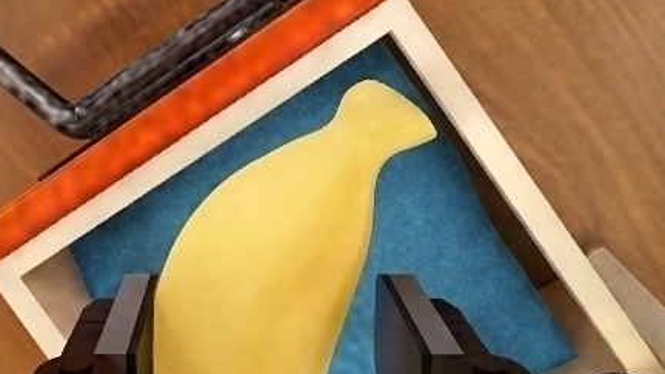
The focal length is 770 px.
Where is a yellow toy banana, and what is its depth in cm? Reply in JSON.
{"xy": [287, 259], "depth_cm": 13.0}
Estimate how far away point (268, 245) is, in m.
0.131
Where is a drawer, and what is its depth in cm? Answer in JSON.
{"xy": [126, 146], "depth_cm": 16.8}
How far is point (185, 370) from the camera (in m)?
0.138
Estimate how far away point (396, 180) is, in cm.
20.6
